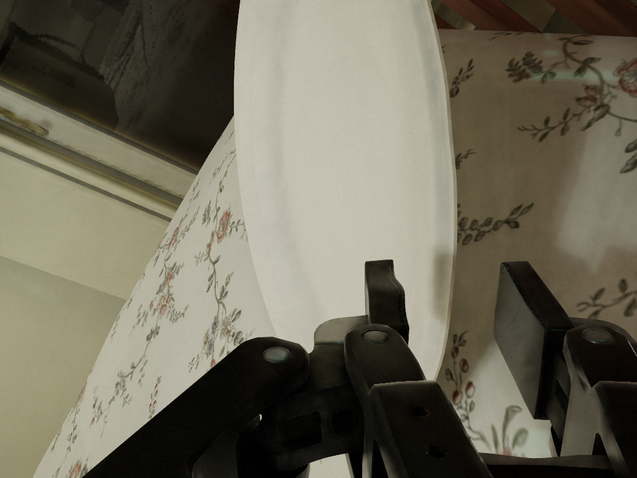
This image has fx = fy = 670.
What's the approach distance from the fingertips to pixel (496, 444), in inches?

Roughly 1.2 in.

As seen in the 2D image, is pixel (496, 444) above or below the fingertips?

Below.

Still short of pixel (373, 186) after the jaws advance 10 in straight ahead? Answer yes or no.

No.

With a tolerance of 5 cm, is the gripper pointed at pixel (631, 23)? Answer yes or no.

No.

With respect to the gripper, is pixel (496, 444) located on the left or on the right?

Right.

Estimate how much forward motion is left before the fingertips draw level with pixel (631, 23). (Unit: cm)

Roughly 18.4 cm.

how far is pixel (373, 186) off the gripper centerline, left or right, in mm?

Left 10 mm.

